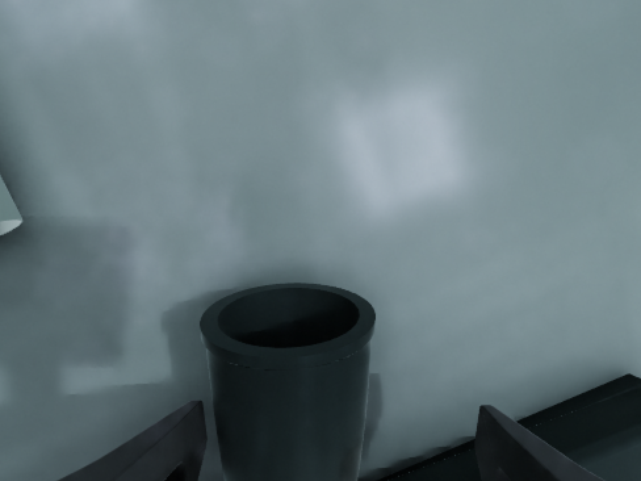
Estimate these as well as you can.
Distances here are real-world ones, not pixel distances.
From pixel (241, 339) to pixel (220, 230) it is 1.6 inches.
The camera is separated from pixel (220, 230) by 5.3 inches.
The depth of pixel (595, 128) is 6.1 inches.
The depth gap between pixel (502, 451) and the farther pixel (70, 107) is 1.5 inches.
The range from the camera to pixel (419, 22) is 5.6 inches.
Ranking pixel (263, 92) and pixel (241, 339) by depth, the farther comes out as pixel (263, 92).
